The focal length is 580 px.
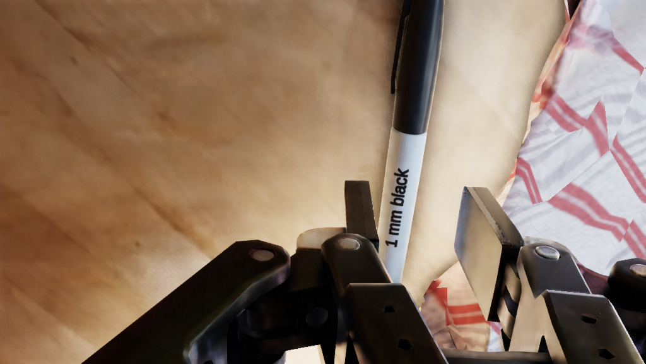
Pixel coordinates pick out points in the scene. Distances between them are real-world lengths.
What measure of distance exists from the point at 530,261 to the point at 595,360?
3.6 centimetres

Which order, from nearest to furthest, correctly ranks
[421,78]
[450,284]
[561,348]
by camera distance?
[561,348], [421,78], [450,284]

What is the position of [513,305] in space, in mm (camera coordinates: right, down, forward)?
(44, 28, 134)

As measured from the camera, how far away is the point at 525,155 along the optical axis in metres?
0.19

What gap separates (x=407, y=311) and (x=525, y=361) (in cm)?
2.2

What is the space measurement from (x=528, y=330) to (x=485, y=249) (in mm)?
36

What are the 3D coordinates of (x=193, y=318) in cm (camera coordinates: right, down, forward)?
(-2.2, 2.3, 9.8)

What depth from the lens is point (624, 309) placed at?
0.12 meters

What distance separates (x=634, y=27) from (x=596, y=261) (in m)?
0.08

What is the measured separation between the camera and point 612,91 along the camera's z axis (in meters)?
0.19

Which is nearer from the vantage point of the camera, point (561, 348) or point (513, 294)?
point (561, 348)

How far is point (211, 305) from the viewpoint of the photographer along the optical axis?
0.332ft

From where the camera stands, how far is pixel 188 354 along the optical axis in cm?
9.1

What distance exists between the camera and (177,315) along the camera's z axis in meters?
0.10

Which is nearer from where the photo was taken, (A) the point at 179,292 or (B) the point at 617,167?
(A) the point at 179,292

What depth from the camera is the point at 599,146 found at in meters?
0.19

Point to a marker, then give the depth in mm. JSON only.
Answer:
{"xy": [392, 240], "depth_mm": 205}

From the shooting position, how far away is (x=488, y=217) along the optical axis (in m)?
0.15
